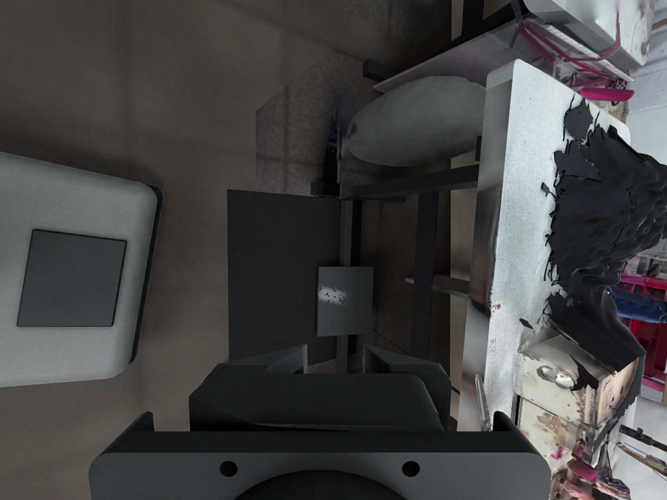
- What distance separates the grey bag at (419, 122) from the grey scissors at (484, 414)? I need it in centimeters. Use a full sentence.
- Taking depth into account, the grey bag at (419, 122) and the grey scissors at (484, 414) are 69.5 centimetres apart.
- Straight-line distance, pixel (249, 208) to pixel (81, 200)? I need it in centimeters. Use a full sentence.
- The 3D distance between pixel (249, 208) and pixel (81, 200) comes to 42.7 centimetres.
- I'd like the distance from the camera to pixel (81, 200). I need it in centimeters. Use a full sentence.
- From the viewpoint of this photo, pixel (81, 200) is 58.9 centimetres away.
